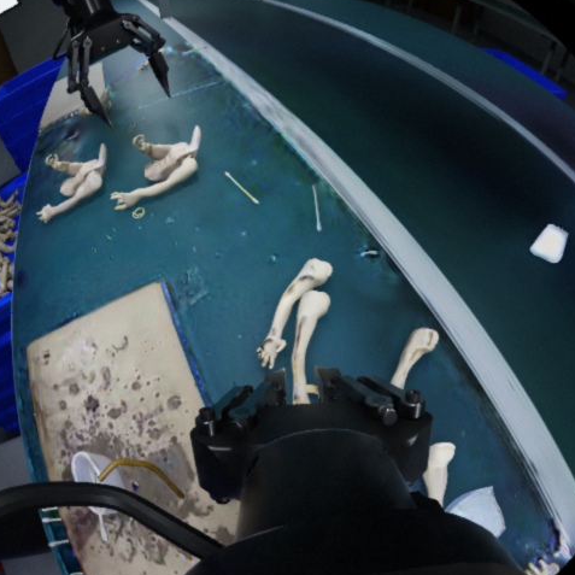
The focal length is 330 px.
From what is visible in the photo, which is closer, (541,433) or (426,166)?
(541,433)

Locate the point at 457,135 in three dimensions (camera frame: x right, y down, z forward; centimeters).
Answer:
(26.8, -24.2, 44.2)

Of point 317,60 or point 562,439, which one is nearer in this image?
point 562,439

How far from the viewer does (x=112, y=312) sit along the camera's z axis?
0.897 feet

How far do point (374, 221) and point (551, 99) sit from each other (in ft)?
2.592

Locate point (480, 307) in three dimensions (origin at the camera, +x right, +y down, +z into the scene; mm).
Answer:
(187, 19, 285)

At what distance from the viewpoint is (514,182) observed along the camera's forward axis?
38.7cm

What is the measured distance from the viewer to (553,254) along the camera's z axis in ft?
1.028

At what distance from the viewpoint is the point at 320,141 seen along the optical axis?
1.326ft

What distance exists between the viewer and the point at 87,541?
0.168 metres

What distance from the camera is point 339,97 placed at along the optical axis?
0.494m

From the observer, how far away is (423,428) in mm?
105

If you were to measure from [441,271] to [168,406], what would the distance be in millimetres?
278

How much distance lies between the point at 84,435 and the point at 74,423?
0.015 meters

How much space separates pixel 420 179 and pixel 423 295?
179 mm

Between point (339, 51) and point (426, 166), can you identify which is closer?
point (426, 166)

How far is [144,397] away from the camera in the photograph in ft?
0.765
